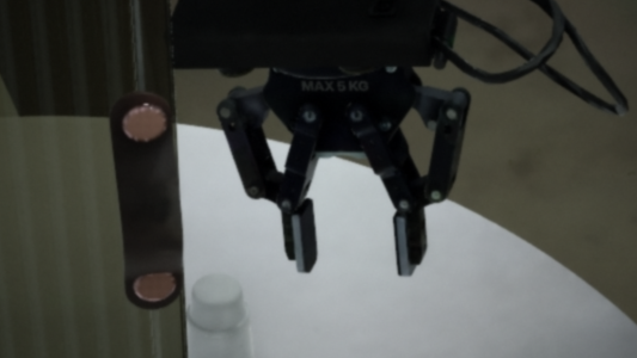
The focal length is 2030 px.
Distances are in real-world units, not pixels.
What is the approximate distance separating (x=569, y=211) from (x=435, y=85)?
306 mm

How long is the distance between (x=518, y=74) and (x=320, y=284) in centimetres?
41.0

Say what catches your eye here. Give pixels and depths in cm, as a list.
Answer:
- white shaker [216, 349]: 119.0 cm

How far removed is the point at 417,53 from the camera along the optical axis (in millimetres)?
955

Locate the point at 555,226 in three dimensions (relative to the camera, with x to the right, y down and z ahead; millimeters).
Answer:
(288, 58, 2462)

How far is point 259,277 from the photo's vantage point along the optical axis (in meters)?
1.296

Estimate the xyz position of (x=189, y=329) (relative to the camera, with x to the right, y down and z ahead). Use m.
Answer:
(-0.076, 0.089, 1.195)

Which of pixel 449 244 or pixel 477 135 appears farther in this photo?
pixel 477 135

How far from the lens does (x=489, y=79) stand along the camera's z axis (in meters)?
0.913

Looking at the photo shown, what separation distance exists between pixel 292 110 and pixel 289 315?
22.3 centimetres

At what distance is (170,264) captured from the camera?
0.717m

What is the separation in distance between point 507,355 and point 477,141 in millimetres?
1367

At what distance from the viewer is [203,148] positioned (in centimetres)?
140.0

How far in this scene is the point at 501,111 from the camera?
2643 mm

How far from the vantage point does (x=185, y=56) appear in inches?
38.92

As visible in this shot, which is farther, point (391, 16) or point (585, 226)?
point (585, 226)

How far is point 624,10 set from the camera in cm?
282.0

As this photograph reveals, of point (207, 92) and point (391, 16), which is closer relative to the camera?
point (391, 16)
